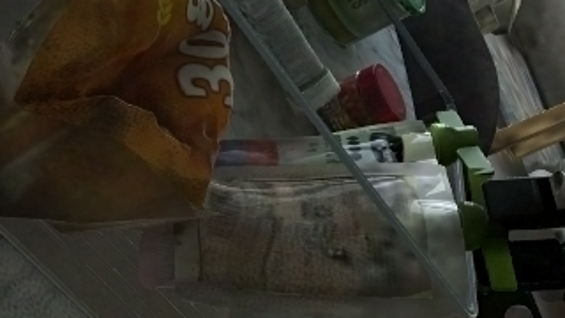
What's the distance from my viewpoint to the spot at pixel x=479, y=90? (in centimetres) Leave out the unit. 100.1
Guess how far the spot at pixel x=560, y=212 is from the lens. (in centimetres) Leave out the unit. 37.2
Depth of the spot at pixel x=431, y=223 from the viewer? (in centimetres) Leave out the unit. 39.6
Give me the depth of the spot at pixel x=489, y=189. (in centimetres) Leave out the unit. 38.2
